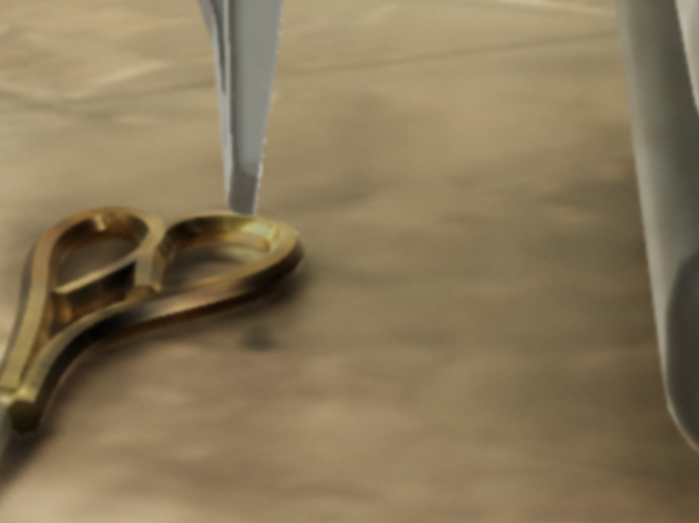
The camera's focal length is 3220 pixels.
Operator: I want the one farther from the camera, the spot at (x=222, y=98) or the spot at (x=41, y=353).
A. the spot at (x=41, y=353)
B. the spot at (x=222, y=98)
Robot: A
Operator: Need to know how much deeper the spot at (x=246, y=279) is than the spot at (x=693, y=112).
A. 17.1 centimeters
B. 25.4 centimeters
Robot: A
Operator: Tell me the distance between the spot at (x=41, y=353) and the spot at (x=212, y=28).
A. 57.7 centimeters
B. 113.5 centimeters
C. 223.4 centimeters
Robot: A
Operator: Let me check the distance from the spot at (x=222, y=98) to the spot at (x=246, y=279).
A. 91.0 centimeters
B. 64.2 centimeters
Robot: B
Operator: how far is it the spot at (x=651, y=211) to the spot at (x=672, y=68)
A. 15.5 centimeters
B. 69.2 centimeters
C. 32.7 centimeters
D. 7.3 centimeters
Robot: D
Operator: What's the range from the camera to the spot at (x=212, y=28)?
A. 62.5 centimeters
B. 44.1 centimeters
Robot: B
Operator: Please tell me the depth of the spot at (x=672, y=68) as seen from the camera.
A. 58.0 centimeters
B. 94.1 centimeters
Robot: B
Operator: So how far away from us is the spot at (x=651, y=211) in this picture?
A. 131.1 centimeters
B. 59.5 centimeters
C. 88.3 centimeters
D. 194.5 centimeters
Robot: C
